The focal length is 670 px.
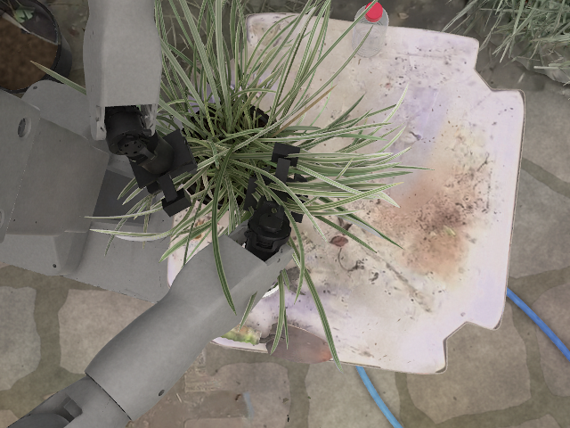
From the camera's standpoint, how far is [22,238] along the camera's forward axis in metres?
1.670

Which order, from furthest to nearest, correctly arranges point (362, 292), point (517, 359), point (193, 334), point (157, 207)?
1. point (517, 359)
2. point (362, 292)
3. point (157, 207)
4. point (193, 334)

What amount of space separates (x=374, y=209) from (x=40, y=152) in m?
0.646

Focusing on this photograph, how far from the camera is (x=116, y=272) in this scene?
1806mm

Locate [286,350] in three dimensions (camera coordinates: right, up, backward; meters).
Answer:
(0.003, -0.273, -1.338)

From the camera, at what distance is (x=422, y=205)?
1.342m

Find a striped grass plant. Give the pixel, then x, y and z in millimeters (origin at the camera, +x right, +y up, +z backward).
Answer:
(246, 156), at (-66, 97, -1133)

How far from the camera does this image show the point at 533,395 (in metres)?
1.972

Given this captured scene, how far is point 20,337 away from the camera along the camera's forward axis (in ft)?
6.787

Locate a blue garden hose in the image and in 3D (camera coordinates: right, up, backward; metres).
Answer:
[533,317], at (0.728, -0.304, -1.965)

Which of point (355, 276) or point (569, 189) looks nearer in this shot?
point (355, 276)

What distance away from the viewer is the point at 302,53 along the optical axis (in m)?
1.371

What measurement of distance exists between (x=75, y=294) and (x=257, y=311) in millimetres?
930

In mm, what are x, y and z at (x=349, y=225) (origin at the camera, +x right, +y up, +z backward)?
(130, -22, -1348)

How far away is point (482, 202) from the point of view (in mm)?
1335

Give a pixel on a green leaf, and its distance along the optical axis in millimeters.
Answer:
[218,22], 1101 millimeters

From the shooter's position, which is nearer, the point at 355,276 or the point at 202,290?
the point at 202,290

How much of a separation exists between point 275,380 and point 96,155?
40.47 inches

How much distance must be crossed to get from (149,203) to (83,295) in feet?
3.390

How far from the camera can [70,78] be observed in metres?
2.100
